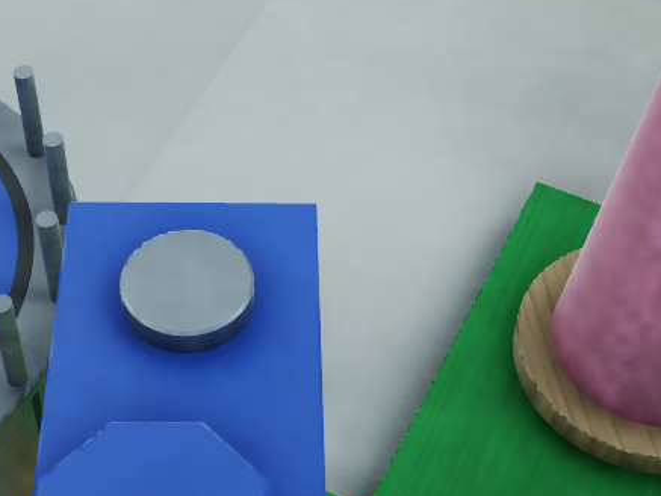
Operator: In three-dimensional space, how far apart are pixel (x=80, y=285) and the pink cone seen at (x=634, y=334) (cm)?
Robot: 16.0
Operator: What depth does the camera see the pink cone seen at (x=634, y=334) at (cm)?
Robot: 26.1
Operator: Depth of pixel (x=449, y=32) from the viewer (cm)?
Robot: 38.0
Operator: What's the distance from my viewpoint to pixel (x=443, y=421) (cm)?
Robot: 28.2
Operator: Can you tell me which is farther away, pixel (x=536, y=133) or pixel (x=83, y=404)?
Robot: pixel (x=536, y=133)
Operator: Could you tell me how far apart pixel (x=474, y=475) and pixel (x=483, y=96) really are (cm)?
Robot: 12.5
